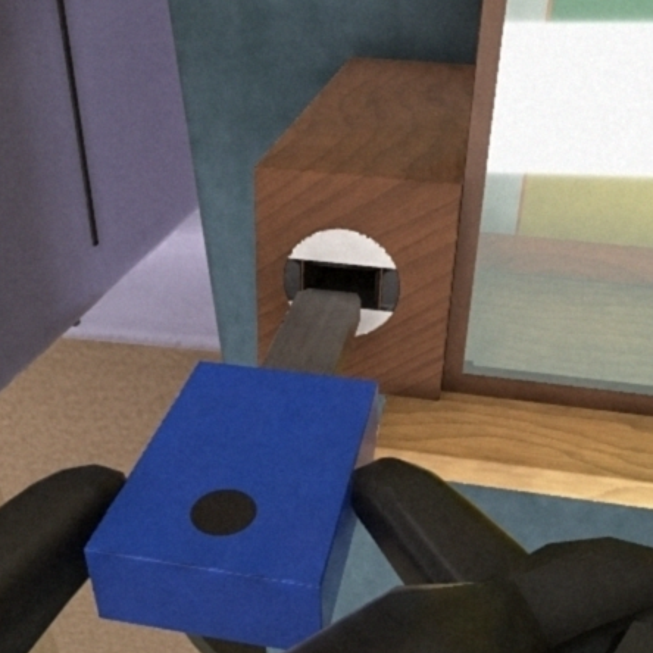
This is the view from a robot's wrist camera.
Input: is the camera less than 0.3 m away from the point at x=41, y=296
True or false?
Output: false
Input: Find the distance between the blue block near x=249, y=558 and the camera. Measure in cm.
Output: 9.5 cm.
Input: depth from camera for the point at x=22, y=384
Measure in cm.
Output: The point at x=22, y=384 sits about 126.9 cm away.
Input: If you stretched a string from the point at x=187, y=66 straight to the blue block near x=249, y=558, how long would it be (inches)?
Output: Estimated: 7.8 in.
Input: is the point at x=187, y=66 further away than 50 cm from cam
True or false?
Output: false
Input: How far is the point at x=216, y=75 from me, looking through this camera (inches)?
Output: Maybe 10.2 in.
